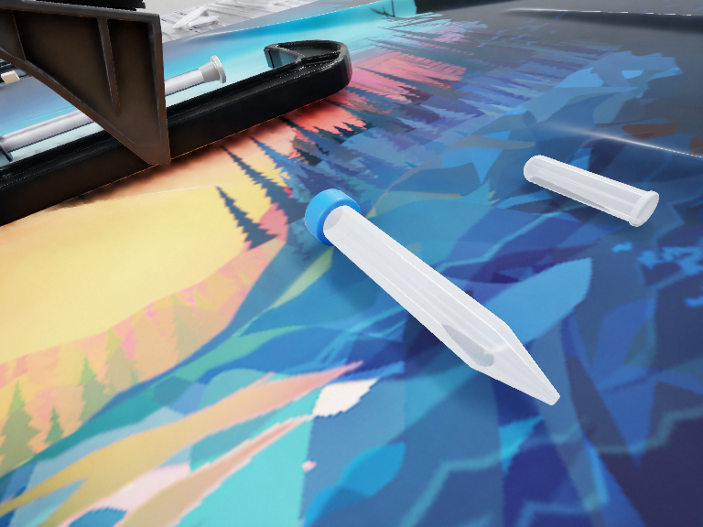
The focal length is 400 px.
**Question:** Camera distance of the small clear plastic tube at column 544, row 168 in cm? Round it.
**Answer:** The range from the camera to the small clear plastic tube at column 544, row 168 is 18 centimetres.

**Question:** Need to know the nearer one: the point at column 526, row 80 or the point at column 642, row 11.
**Answer:** Between the point at column 526, row 80 and the point at column 642, row 11, the lens is nearest to the point at column 526, row 80.

**Question:** How far away from the viewer does the point at column 633, row 370 sit in cm? Round it.
**Answer:** From the viewpoint of this photo, the point at column 633, row 370 is 11 centimetres away.

